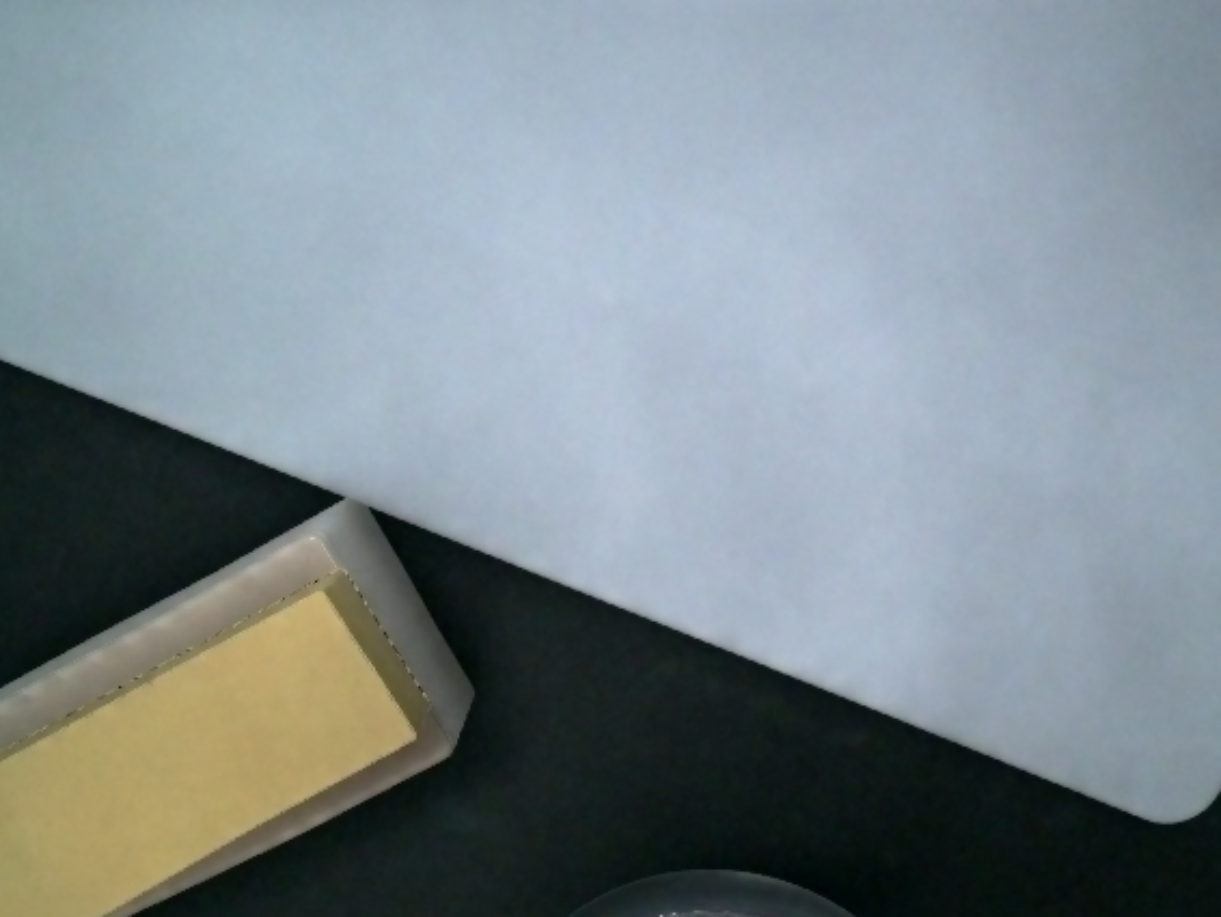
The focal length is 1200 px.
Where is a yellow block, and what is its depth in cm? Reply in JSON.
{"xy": [11, 859], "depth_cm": 16.8}
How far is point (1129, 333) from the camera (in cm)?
17.7
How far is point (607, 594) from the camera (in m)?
0.19
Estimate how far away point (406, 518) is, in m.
0.18
